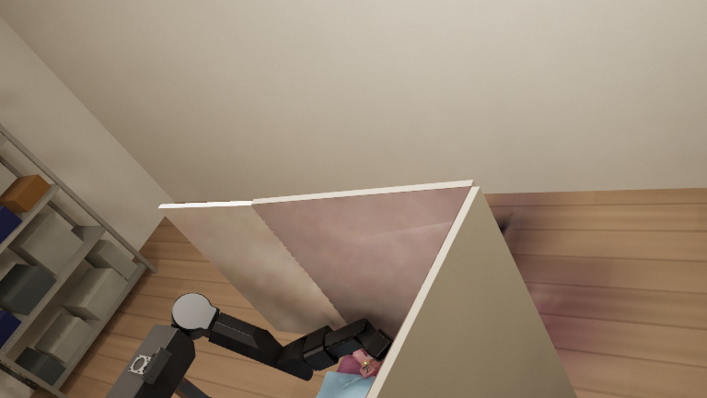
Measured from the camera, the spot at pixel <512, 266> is 1.29 m away.
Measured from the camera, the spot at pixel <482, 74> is 2.62 m away.
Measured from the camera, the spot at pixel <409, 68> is 2.76 m away.
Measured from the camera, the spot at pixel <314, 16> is 2.75 m away.
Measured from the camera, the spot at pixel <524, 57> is 2.47 m away.
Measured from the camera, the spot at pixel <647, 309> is 2.34 m away.
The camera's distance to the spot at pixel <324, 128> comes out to 3.35 m.
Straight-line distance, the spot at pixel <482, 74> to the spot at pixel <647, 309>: 1.21 m.
